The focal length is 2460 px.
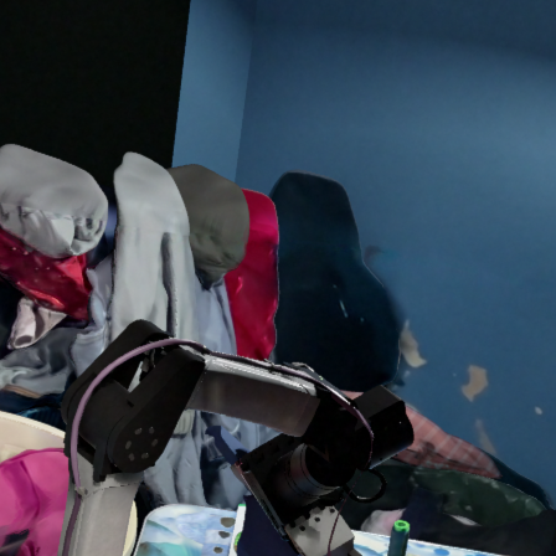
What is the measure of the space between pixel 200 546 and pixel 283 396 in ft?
1.691

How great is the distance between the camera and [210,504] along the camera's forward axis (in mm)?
3193

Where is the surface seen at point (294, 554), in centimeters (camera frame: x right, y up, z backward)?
(1.8, -29.9, -266.1)

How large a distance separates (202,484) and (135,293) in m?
0.291

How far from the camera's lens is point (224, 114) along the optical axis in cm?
392.1

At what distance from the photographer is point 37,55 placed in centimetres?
350.0

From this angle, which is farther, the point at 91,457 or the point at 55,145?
the point at 55,145

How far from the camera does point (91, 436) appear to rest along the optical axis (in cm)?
229.2

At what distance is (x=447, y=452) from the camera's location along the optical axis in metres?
3.394

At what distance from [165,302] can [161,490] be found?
23.9 cm

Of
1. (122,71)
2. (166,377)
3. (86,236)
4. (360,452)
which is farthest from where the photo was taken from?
(122,71)

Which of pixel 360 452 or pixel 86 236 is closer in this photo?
pixel 360 452

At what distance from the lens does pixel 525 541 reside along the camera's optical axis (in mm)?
3269

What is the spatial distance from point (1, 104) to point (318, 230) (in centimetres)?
50.6

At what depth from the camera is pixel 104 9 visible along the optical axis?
3.563 meters

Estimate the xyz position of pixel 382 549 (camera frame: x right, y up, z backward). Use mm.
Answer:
(124, -321, -2911)

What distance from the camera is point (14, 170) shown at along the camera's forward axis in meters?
3.171
